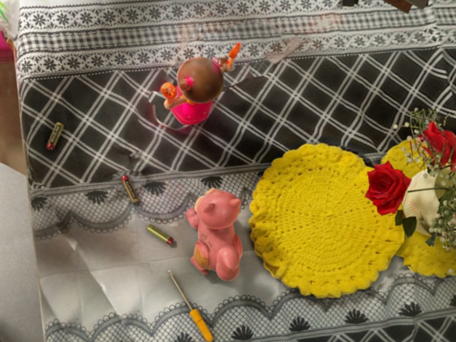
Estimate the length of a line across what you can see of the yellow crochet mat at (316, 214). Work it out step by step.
Physical size ≈ 27.8 cm
Edges: (284, 153), (356, 290)
Size in the image = √((356 - 284)² + (290 - 153)²) = 155 px
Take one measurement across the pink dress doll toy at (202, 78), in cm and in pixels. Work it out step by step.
Physical size ≈ 7.8 cm
Edges: (180, 66), (221, 89)
Size in the image = √((221 - 180)² + (89 - 66)²) = 47 px
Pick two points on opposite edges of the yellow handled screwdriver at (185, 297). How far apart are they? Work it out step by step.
Physical size ≈ 13.7 cm
Edges: (170, 270), (210, 341)
Size in the image = √((210 - 170)² + (341 - 270)²) = 81 px
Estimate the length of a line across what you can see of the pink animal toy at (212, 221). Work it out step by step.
Physical size ≈ 14.1 cm
Edges: (212, 187), (214, 270)
Size in the image = √((214 - 212)² + (270 - 187)²) = 83 px
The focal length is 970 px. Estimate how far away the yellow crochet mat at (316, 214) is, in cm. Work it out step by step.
Distance from the camera = focal length × physical size / size in the image = 970 × 27.8 / 155 = 174.0 cm
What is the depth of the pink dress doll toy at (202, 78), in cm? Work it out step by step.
Distance from the camera = focal length × physical size / size in the image = 970 × 7.8 / 47 = 161.0 cm
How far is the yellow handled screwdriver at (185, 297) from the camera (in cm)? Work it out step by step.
Distance from the camera = focal length × physical size / size in the image = 970 × 13.7 / 81 = 164.1 cm
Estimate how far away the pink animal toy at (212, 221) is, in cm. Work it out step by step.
Distance from the camera = focal length × physical size / size in the image = 970 × 14.1 / 83 = 164.8 cm
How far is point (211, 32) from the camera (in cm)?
179.3
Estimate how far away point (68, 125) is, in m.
1.682
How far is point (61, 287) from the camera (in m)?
1.608
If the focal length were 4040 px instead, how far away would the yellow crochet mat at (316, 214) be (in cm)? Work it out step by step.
Distance from the camera = focal length × physical size / size in the image = 4040 × 27.8 / 155 = 724.6 cm
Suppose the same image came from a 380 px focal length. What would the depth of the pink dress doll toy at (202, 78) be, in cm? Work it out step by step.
Distance from the camera = focal length × physical size / size in the image = 380 × 7.8 / 47 = 63.1 cm
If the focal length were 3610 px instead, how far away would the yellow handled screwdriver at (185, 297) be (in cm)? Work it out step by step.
Distance from the camera = focal length × physical size / size in the image = 3610 × 13.7 / 81 = 610.6 cm
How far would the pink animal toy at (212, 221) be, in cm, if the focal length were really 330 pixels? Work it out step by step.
Distance from the camera = focal length × physical size / size in the image = 330 × 14.1 / 83 = 56.1 cm
